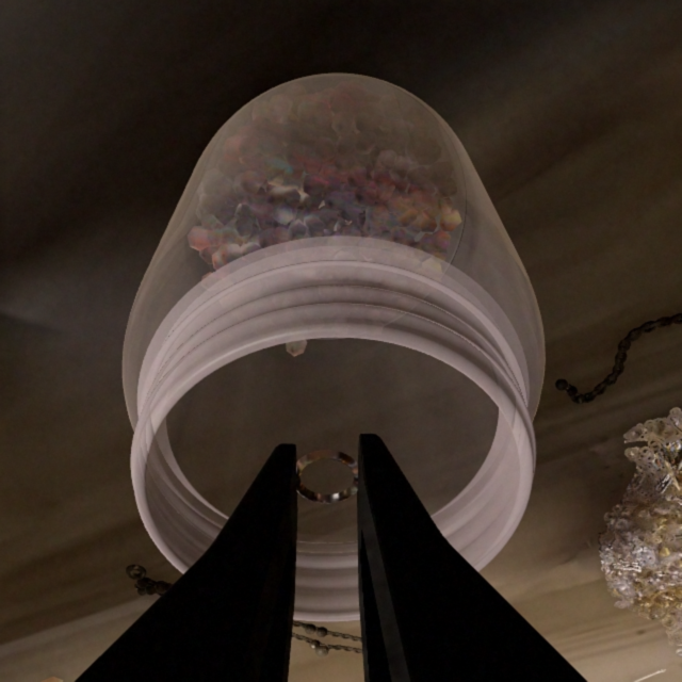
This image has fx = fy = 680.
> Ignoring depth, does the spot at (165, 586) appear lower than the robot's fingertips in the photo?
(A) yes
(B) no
A
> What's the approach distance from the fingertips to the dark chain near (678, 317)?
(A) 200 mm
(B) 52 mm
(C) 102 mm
C
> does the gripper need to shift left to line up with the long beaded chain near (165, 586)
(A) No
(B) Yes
B
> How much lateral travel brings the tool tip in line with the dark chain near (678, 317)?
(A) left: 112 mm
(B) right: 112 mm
B
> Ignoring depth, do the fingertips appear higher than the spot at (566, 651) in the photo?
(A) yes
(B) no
A
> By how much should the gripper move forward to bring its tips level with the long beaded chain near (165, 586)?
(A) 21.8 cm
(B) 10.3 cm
B
